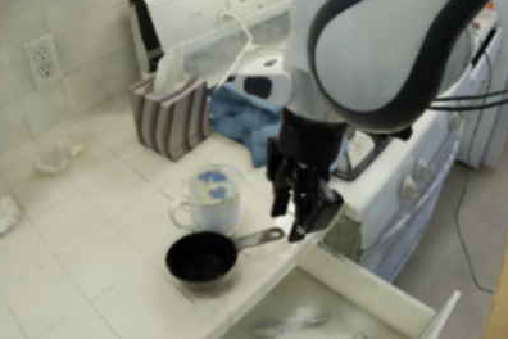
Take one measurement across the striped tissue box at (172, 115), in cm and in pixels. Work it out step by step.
Physical size ≈ 15.2 cm
Edge pixels: (134, 124), (208, 108)
Apparent size = √((208 − 134)² + (124 − 108)²) = 76 px
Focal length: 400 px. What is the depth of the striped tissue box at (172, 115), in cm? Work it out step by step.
Depth = focal length × physical size ÷ apparent size = 400 × 15.2 ÷ 76 = 80.0 cm
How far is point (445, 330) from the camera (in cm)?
122.3
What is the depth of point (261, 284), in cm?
52.8
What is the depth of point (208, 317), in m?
0.491
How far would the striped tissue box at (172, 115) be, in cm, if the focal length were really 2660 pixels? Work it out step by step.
Depth = focal length × physical size ÷ apparent size = 2660 × 15.2 ÷ 76 = 532.0 cm
